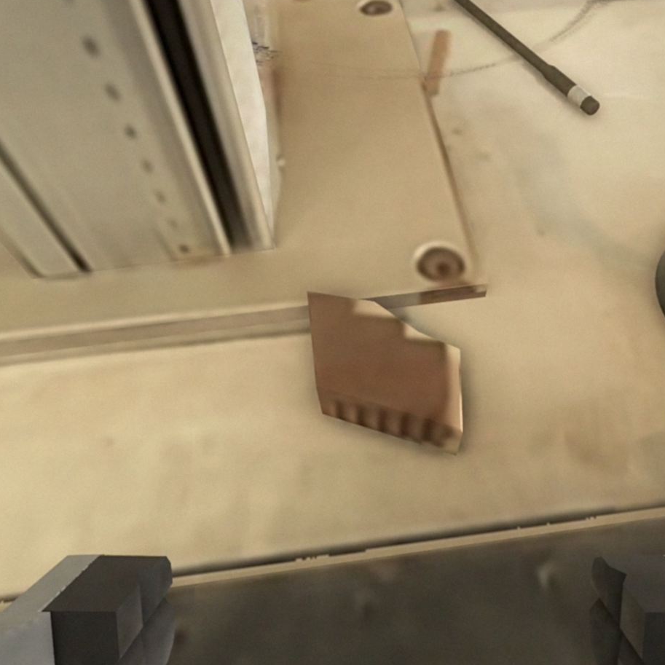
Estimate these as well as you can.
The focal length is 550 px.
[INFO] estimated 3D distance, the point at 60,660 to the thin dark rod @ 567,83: 24.5 cm
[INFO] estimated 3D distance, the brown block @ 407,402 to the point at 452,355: 1.8 cm
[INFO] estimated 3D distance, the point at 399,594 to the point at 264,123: 16.8 cm
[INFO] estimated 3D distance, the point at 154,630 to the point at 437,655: 6.2 cm
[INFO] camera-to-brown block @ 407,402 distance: 13.4 cm
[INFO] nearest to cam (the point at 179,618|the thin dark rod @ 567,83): the point at 179,618
